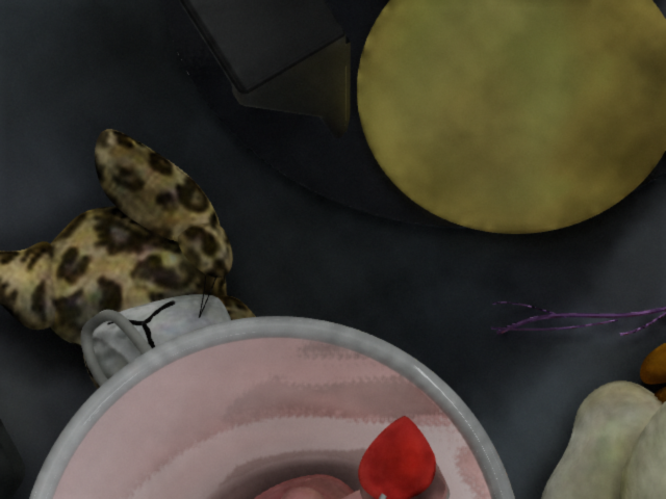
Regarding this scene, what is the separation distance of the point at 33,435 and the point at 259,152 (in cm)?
8.0

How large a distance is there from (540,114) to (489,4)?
0.099 feet

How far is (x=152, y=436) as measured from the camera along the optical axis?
28.2 cm

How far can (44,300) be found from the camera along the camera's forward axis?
333 millimetres

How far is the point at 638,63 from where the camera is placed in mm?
361

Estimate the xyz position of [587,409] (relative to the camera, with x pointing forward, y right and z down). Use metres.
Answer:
(0.328, 0.052, 0.033)

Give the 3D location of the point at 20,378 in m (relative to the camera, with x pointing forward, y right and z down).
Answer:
(0.352, -0.068, 0.028)

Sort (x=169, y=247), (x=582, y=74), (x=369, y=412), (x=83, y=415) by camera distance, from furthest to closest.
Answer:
(x=582, y=74), (x=169, y=247), (x=369, y=412), (x=83, y=415)

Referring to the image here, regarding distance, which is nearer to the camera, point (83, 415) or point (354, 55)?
point (83, 415)

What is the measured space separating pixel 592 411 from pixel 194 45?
127mm

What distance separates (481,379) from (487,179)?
1.76 inches

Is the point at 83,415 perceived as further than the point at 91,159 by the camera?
No

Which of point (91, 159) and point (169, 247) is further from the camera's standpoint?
point (91, 159)

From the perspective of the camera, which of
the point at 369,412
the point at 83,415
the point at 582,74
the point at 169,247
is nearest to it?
the point at 83,415

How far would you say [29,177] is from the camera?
36.9cm

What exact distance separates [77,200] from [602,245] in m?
0.118

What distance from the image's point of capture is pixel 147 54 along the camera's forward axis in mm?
377

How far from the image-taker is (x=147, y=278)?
13.01 inches

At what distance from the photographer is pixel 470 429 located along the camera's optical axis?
251mm

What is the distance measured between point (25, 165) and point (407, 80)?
3.54 inches

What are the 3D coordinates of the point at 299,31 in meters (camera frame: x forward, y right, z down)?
(0.269, -0.006, -0.036)

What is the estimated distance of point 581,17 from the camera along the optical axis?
1.201 ft

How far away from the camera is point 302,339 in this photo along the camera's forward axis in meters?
0.260
